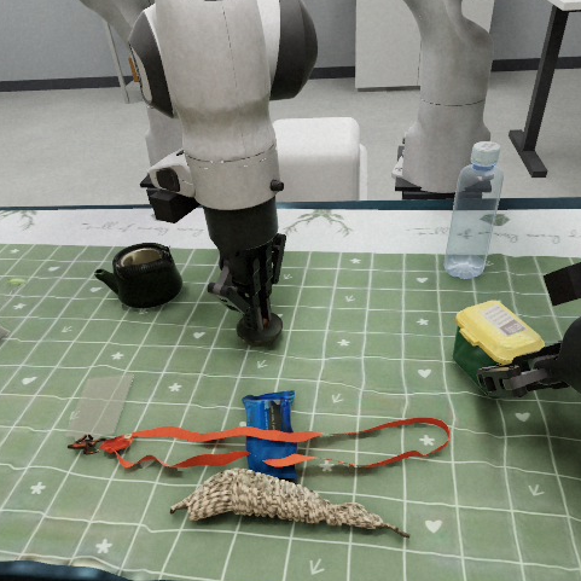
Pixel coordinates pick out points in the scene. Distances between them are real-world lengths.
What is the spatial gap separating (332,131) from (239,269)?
2.316ft

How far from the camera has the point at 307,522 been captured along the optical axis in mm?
421

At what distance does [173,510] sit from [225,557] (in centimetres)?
6.5

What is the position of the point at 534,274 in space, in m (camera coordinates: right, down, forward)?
(0.346, -0.016, 0.729)

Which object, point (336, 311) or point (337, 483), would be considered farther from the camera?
point (336, 311)

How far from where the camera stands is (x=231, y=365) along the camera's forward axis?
2.024 feet

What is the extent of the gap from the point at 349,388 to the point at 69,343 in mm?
374

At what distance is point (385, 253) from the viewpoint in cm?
80.6

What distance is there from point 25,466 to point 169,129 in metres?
0.68

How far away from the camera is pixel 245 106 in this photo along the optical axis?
46.3 cm

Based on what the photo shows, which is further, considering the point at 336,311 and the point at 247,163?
the point at 336,311

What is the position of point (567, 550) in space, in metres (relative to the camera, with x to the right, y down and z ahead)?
(0.233, 0.219, 0.392)

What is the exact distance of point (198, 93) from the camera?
45.2 cm

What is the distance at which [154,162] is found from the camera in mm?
1075

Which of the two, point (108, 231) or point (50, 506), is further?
point (108, 231)

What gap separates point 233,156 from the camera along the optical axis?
47.9 centimetres

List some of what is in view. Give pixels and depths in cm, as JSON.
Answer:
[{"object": "clear plastic bottle", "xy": [468, 219], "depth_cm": 67.9}, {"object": "blue packet", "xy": [261, 411], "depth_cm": 51.8}, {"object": "translucent card holder", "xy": [91, 412], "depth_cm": 56.3}, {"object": "orange lanyard", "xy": [151, 433], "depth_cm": 53.2}]

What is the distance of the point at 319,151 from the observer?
1110 millimetres
